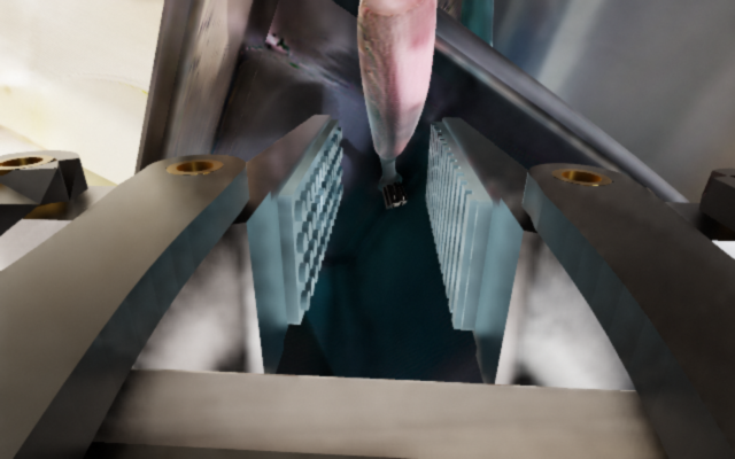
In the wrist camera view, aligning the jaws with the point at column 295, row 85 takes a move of 36mm to the left and 13mm up.
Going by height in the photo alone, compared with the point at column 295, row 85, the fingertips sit lower.
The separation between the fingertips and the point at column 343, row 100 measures 72mm.
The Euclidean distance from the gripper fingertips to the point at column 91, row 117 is 147mm.
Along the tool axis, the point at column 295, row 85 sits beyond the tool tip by 63mm.
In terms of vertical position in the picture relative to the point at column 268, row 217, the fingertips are further up.
